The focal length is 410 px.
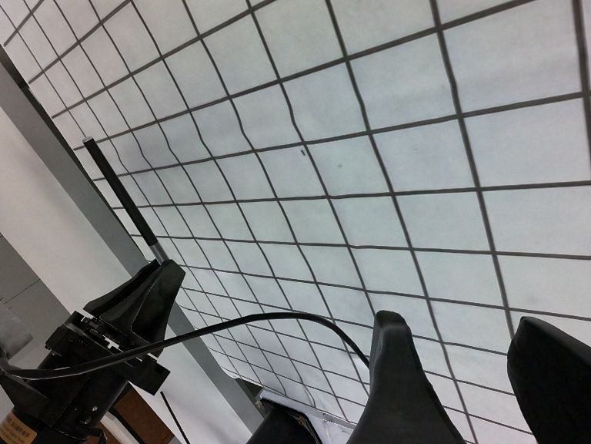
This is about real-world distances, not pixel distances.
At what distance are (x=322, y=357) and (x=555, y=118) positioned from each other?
300mm

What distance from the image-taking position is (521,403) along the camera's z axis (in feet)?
0.360

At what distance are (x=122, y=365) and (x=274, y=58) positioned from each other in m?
0.225

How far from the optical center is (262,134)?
0.267 meters

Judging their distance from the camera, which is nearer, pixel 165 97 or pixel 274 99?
pixel 274 99

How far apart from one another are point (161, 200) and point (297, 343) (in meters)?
0.194

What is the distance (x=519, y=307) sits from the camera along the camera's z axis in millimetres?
229

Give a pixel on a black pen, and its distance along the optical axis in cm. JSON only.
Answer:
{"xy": [148, 230], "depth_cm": 34.3}

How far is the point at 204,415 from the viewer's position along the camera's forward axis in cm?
84.7

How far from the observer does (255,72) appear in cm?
24.3

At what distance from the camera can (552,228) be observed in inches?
7.57

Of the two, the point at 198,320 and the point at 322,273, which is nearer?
the point at 322,273

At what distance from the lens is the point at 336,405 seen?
439 mm

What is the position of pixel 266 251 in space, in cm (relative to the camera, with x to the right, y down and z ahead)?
(-2.4, 2.5, 34.9)

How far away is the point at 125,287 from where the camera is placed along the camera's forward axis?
345 millimetres

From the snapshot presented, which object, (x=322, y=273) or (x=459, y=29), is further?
(x=322, y=273)

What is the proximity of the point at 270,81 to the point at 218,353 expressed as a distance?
0.432 metres

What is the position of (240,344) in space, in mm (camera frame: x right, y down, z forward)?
(-67, 149, 505)
